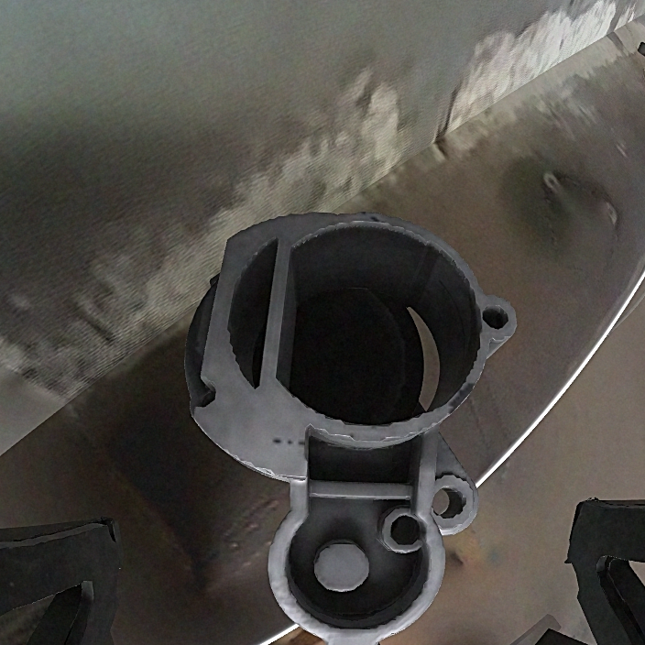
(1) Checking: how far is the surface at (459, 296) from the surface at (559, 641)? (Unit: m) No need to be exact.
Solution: 0.78
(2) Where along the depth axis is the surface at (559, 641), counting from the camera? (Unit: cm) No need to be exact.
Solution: 50
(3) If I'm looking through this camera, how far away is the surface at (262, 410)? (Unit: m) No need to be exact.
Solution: 0.12
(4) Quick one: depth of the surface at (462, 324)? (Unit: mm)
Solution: 146
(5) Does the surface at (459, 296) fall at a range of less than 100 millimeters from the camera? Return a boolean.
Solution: false
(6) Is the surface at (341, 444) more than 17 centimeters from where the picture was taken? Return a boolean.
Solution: false
